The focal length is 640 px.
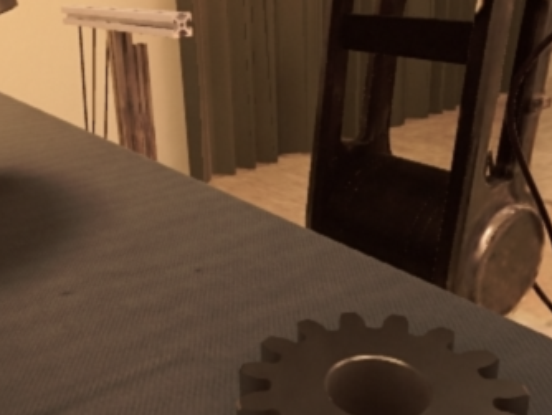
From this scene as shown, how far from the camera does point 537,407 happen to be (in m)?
0.134

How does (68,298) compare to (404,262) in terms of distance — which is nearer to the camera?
(68,298)

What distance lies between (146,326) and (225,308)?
0.070 ft

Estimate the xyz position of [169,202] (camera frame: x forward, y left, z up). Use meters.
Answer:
(0.239, 0.041, 0.002)

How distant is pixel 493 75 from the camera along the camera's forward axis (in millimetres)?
473

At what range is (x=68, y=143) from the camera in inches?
12.57

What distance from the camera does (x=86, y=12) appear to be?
1321mm

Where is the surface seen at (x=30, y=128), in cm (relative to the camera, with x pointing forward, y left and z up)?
(35.1, 14.1, 4.5)

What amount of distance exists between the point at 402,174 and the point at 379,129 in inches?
2.73

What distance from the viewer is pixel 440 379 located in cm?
10.0

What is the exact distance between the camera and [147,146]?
53.75 inches

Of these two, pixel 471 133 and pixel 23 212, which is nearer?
pixel 23 212

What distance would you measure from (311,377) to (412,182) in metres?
0.487

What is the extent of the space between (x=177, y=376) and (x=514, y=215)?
439 mm

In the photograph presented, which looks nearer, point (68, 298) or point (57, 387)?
point (57, 387)

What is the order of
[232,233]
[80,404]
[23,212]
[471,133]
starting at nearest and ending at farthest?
[80,404] < [232,233] < [23,212] < [471,133]

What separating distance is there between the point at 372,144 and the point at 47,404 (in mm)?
532

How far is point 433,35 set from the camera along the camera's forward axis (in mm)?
502

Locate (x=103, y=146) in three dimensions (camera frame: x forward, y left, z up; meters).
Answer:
(0.311, 0.087, 0.031)

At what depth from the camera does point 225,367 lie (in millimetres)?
145

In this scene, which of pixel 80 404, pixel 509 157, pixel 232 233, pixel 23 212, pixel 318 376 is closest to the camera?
pixel 318 376

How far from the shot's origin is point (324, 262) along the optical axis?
19.2cm

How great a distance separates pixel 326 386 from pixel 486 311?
0.080m
